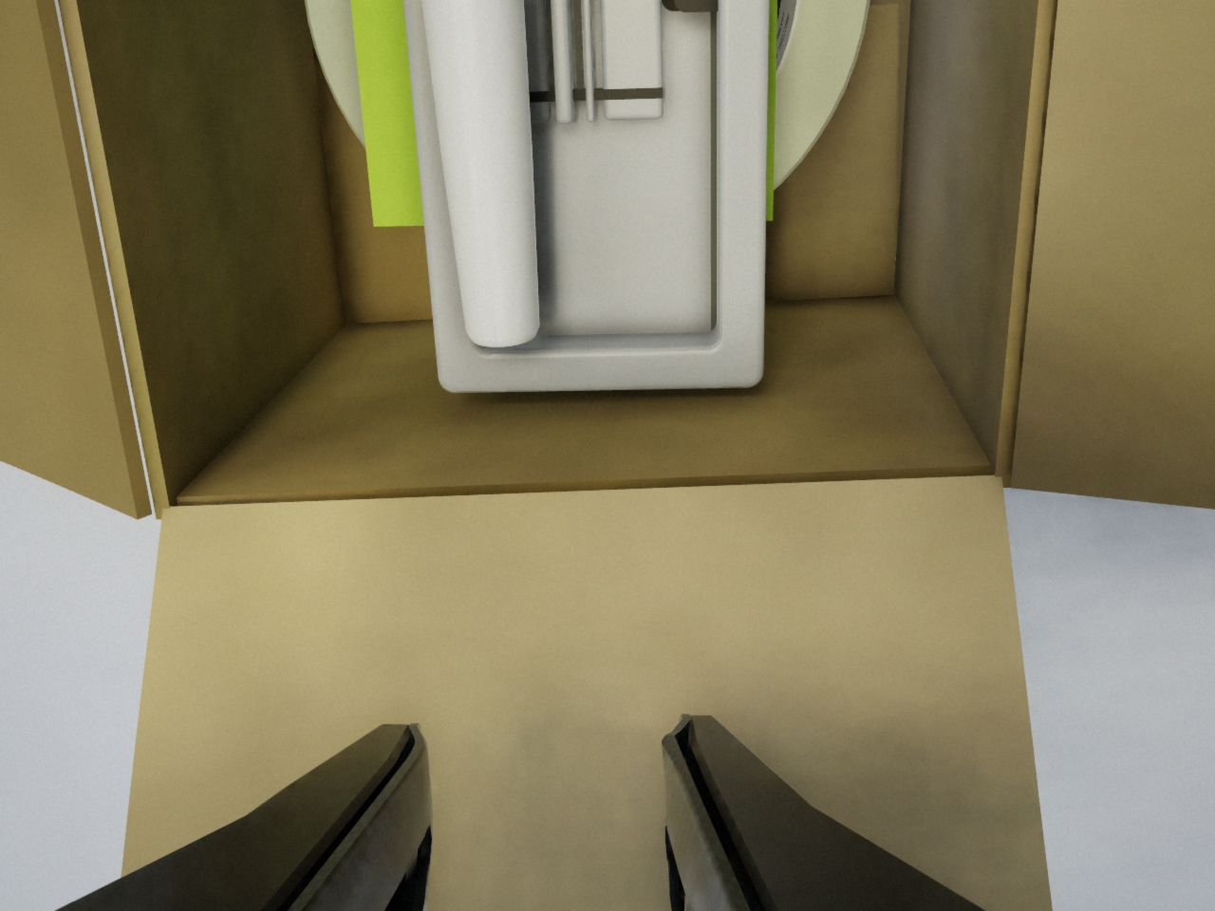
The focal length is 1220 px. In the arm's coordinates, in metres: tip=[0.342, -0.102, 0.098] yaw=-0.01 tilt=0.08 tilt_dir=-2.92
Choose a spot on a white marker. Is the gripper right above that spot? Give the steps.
White marker: at (498, 159)
Going straight down, the gripper lands at: (600, 547)
Error right in the image ~ -0.017 m
Error up in the image ~ 0.054 m
Image right, in the arm's axes = (cos(yaw), sin(yaw)) = (cos(-0.01), sin(-0.01)) = (1.000, -0.010)
Image up, in the arm's axes = (-sin(yaw), cos(yaw)) = (0.010, 1.000)
Move = error right * image right + error up * image up = -0.017 * (1.000, -0.010) + 0.054 * (0.010, 1.000) = (-0.016, 0.054) m
Goal = tip + move = (0.342, -0.102) + (-0.016, 0.054) = (0.326, -0.048) m
Length of the move = sqrt((-0.016)**2 + 0.054**2) = 0.056 m
Lined up (within 0.02 m)? 0.056 >= 0.02, so no
